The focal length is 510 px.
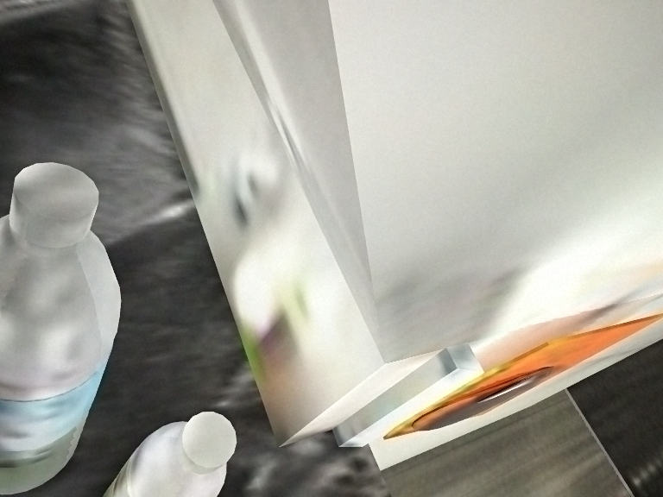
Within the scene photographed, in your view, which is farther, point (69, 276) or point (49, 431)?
point (49, 431)

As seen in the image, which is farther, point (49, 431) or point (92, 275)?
point (49, 431)

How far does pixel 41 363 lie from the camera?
234 mm

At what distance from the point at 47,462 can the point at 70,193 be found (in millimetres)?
220

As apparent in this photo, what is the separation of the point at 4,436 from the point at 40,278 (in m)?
0.122

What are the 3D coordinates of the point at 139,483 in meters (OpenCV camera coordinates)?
(-0.108, 0.132, 0.286)

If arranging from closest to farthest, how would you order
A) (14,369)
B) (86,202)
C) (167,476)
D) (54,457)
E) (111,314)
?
(86,202) < (14,369) < (111,314) < (167,476) < (54,457)

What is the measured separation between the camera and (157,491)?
28.1 centimetres

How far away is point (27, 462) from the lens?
315 millimetres

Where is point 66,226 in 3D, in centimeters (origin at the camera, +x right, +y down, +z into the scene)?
(-10.4, -0.9, 20.0)

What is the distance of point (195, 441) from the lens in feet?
0.879

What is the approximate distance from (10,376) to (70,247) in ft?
0.238

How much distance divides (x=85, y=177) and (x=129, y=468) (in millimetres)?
185

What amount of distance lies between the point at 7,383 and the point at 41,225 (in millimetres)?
90

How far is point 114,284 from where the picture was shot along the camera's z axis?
25.8cm

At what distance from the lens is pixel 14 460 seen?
30.7 cm

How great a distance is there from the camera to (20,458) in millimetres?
305

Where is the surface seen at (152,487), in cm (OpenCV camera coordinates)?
(-9.9, 13.2, 28.2)

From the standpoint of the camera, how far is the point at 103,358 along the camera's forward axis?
276 mm

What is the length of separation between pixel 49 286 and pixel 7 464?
0.165 m

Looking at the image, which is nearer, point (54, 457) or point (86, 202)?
point (86, 202)

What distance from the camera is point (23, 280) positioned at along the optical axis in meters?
0.213

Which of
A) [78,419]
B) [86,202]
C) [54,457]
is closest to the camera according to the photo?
[86,202]
